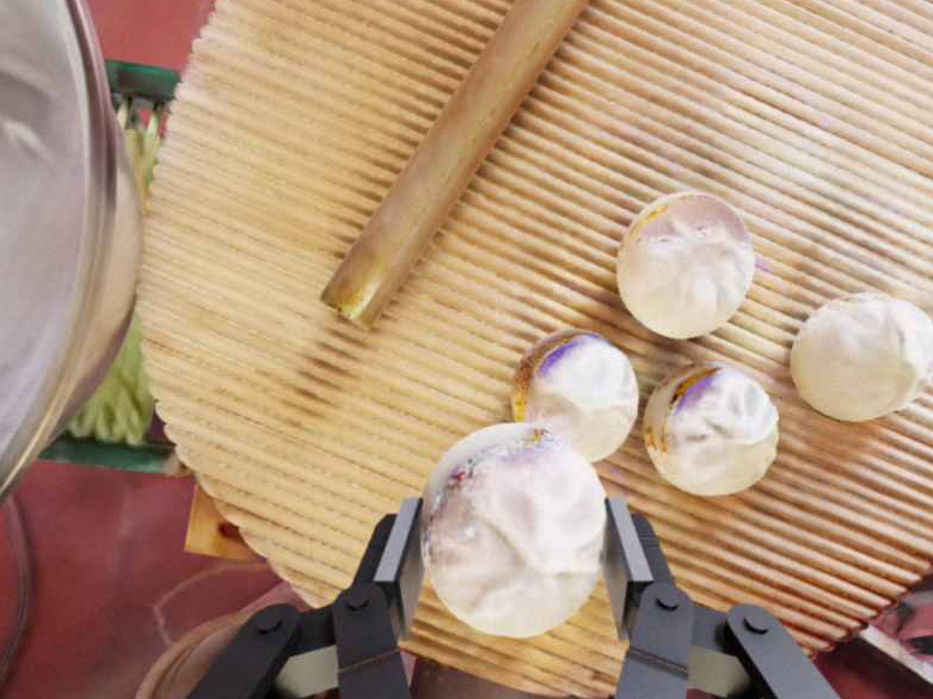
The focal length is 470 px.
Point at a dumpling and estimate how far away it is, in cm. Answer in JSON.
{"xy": [497, 507], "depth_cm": 12.7}
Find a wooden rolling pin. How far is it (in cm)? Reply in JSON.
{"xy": [399, 239], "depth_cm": 21.6}
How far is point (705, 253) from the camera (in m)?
0.201
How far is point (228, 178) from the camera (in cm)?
24.1
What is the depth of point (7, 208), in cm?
27.3
